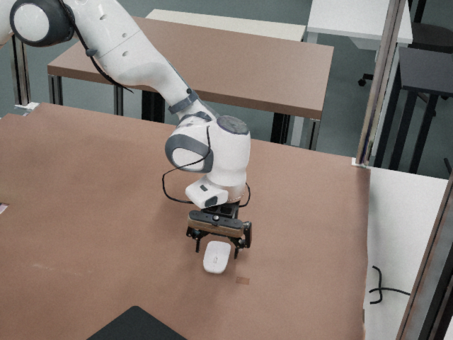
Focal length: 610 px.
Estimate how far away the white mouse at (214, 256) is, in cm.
144.9
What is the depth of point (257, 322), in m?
1.296
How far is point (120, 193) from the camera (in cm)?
167.1
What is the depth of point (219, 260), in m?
1.426
